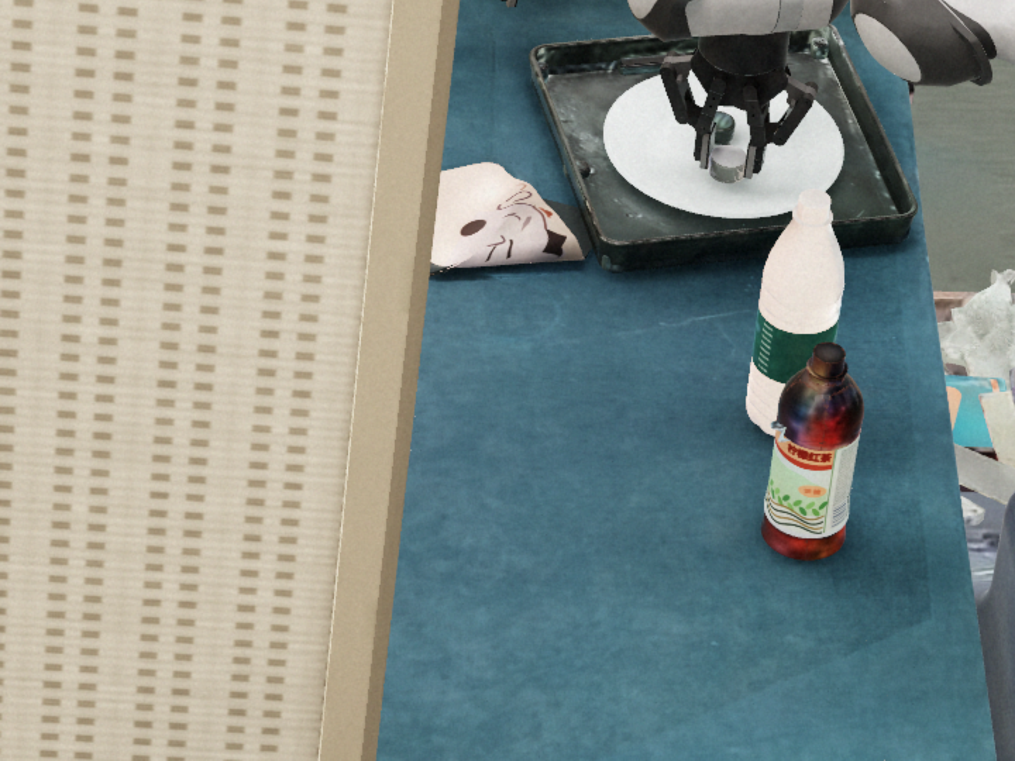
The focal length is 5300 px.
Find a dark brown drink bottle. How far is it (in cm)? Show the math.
Pixel: (823, 395)
Edge pixels: (774, 445), (855, 457)
Size in the image = √((855 - 774)² + (457 - 445)²) = 82 px
Real size ≈ 6.4 cm
Depth = focal length × real size / size in the image = 5300 × 6.4 / 82 = 413.7 cm
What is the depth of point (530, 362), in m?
4.311
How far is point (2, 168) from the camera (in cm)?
321.9
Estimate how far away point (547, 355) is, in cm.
432.0
